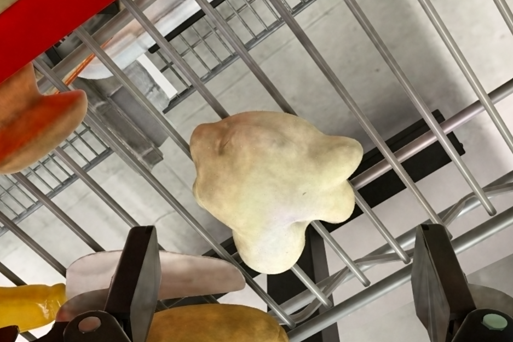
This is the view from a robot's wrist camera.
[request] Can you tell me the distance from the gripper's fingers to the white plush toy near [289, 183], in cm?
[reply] 1.7 centimeters
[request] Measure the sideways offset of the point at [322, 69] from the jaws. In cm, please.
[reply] Right by 1.3 centimeters
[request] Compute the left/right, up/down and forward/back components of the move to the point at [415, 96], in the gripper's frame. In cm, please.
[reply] Right by 4.7 centimeters, up by 2.8 centimeters, forward by 4.5 centimeters
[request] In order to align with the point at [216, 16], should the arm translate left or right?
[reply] Left
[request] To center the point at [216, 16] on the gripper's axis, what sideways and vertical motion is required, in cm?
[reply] Left by 2.3 centimeters, up by 5.6 centimeters
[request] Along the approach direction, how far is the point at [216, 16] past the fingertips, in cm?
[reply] 4.6 centimeters
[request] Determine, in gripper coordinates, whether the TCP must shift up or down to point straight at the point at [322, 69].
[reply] Up
